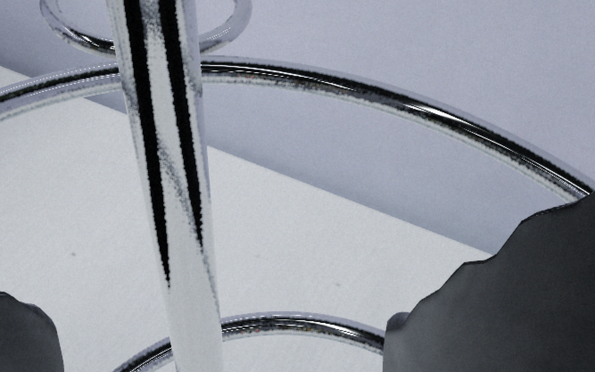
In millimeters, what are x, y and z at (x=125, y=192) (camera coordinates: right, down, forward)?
(-114, 4, 440)

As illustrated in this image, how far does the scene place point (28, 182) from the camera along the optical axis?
0.441 metres

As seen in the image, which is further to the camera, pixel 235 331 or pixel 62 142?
pixel 62 142

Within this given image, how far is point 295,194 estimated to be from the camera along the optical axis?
1.470ft

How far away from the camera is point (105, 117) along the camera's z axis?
1.623 feet

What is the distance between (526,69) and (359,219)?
0.440 ft

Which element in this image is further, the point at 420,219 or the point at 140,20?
the point at 420,219

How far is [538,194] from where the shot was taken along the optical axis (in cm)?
42.1

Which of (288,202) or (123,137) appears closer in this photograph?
(288,202)

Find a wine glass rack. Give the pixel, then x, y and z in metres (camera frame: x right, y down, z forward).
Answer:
(152, 33), at (-0.009, -0.010, 0.043)

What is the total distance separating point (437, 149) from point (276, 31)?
0.127 metres

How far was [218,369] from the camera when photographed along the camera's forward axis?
7.7 centimetres

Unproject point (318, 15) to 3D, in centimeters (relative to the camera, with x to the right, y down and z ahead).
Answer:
(1.2, -10.3, 41.3)

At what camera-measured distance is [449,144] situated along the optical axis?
0.427 metres

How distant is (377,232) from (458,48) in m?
0.121

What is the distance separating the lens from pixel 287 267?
403 millimetres

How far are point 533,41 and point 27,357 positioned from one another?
349 mm

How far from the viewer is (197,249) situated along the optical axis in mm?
59
